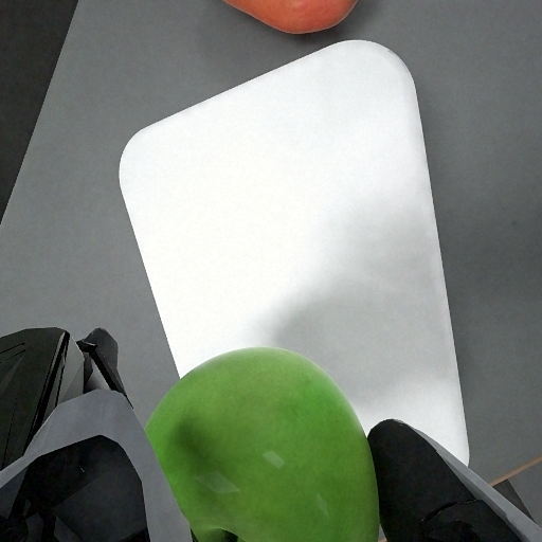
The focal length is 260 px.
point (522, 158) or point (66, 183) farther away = point (66, 183)
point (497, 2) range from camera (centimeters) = 17.4
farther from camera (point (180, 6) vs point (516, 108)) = point (180, 6)
